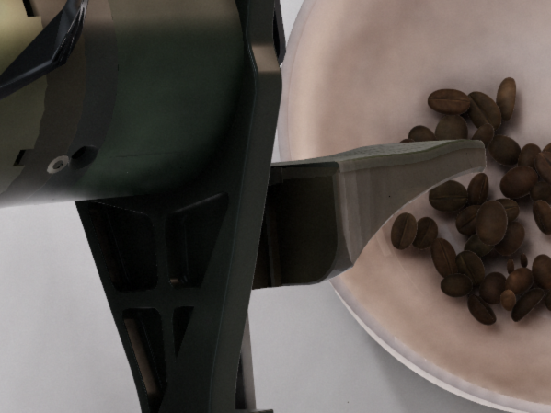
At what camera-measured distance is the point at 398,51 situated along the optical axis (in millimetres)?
869

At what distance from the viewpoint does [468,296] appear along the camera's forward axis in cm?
86.5

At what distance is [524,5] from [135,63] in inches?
10.67

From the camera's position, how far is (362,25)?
0.854 meters

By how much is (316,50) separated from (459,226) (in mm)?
68

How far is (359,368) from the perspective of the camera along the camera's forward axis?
2.830ft

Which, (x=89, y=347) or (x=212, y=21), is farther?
(x=89, y=347)

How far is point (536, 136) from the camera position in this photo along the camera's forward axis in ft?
2.892

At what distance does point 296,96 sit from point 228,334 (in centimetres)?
17.2

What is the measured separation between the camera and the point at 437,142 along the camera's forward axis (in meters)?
0.716

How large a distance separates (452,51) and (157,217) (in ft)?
0.749

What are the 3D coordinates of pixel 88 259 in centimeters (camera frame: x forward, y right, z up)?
(86.5, -4.9, -1.4)

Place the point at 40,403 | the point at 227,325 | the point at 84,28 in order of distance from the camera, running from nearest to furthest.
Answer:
the point at 84,28 → the point at 227,325 → the point at 40,403

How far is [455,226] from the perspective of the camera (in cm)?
87.2

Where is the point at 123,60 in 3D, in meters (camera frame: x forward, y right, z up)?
(0.621, -0.029, 0.028)

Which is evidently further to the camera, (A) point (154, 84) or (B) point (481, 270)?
(B) point (481, 270)

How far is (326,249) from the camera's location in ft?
2.186
